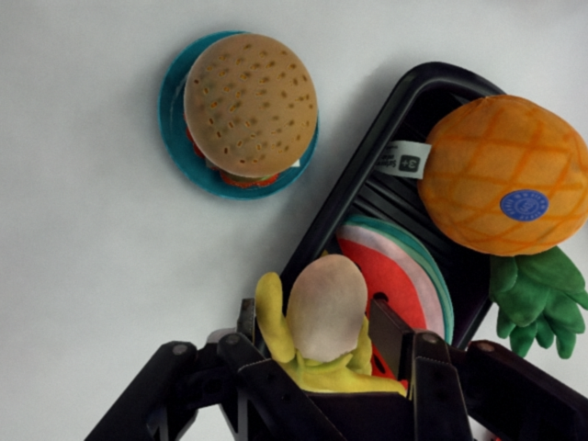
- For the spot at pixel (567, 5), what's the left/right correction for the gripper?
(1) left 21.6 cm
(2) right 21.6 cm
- 2
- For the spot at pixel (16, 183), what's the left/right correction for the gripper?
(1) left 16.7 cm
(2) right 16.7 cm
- 1
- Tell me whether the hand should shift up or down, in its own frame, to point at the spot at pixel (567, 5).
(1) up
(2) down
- 1
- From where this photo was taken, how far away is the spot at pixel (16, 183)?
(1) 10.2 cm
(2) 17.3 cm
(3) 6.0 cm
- 2
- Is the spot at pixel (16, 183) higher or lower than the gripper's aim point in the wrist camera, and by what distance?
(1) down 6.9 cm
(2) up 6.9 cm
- 2
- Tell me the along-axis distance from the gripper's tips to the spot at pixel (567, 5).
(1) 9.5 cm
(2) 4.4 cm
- 1
